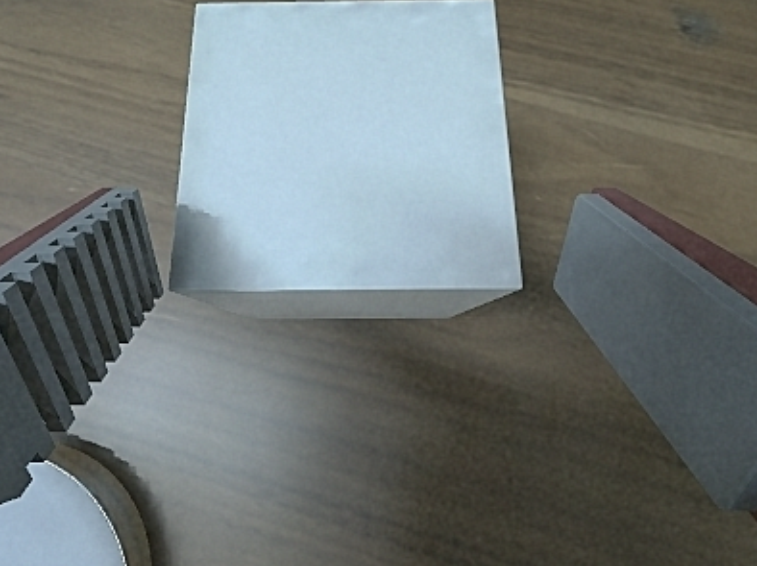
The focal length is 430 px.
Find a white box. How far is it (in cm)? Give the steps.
Position in the image: (306, 202)
Opposite edges: (180, 162), (508, 157)
Apparent size = sqrt((508 - 180)^2 + (162 - 157)^2) = 328 px
True size ≈ 6.6 cm
Depth = focal length * true size / apparent size = 430 * 6.6 / 328 = 8.7 cm
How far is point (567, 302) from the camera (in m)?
0.072
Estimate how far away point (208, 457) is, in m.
0.134
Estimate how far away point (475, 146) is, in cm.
8.6
